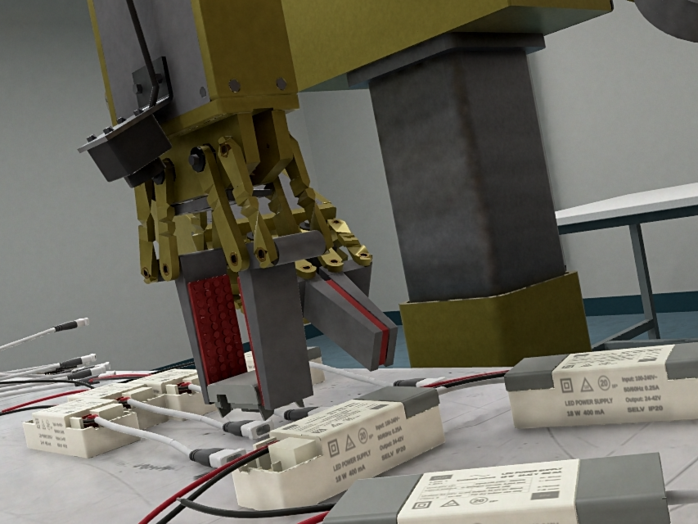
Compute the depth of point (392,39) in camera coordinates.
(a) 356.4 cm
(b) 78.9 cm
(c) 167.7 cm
(b)

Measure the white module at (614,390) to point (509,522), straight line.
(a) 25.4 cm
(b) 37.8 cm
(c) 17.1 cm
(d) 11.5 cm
(c)

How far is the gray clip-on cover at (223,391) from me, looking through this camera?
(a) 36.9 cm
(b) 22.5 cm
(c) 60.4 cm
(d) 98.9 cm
(a)

